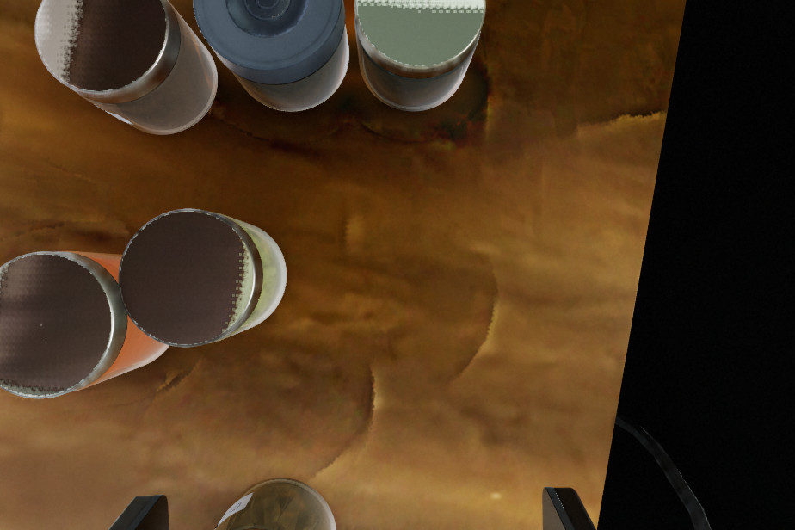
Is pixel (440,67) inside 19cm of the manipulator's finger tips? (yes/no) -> No.
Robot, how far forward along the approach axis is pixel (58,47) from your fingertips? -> The axial distance from the jaws to pixel (58,47) is 17.0cm.
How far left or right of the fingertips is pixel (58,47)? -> The side offset from the fingertips to pixel (58,47) works out to 16.9cm left.
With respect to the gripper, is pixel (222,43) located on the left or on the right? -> To line up with pixel (222,43), the gripper must shift left.
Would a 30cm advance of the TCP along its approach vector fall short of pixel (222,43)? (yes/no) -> No.
